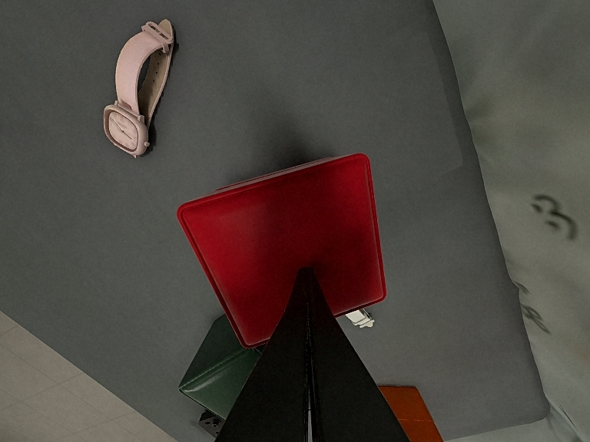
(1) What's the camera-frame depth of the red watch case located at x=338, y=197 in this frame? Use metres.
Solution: 0.093 m
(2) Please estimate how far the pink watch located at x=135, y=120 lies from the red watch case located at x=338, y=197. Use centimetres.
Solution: 17.4 cm
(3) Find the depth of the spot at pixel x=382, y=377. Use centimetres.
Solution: 26.1 cm
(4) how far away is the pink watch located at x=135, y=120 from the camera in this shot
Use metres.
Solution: 0.144 m
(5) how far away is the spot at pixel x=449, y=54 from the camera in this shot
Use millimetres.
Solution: 136 mm
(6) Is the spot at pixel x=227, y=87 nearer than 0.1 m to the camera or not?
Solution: No
